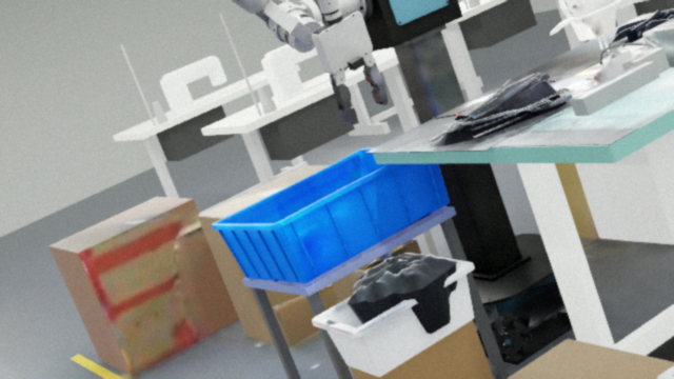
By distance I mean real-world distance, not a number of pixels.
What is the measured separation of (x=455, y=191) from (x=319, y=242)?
721 mm

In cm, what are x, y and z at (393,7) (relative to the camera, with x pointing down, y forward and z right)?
(-56.2, 326.6, 17.4)

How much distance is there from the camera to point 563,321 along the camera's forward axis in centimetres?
358.3

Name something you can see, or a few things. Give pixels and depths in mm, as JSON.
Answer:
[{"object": "cardboard box", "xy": [159, 235], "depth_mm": 4771}, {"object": "blue plastic bin", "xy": [368, 199], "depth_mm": 2985}]

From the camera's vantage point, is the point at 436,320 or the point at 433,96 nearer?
the point at 436,320

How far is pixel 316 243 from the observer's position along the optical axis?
114.44 inches

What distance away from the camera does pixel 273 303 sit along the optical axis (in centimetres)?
438.2

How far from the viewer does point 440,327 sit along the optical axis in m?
2.65

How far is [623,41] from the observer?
313.0 cm

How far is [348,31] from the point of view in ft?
9.57

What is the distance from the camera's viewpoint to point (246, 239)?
3.03 meters

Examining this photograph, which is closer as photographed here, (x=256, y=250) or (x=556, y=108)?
(x=556, y=108)

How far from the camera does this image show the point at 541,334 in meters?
3.55

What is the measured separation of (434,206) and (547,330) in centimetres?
75.8

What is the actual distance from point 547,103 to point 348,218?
0.65 meters

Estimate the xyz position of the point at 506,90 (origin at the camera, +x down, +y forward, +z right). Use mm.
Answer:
(-261, 2769, 443)

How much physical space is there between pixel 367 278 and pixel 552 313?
903mm

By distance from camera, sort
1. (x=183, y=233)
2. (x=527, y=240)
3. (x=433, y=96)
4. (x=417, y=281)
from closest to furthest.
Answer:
1. (x=417, y=281)
2. (x=433, y=96)
3. (x=527, y=240)
4. (x=183, y=233)
